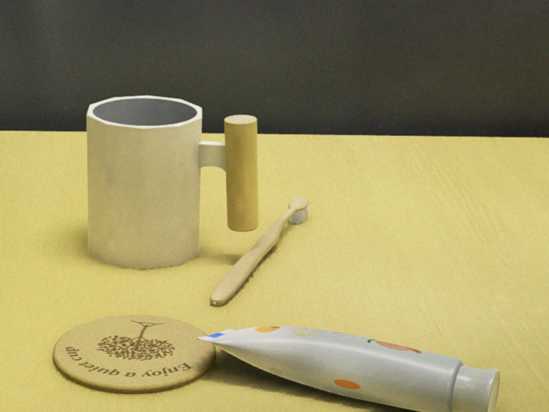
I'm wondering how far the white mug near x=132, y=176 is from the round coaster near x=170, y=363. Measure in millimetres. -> 170 mm
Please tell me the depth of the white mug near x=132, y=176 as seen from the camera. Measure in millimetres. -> 871 mm
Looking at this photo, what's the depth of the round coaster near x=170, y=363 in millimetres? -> 751 mm
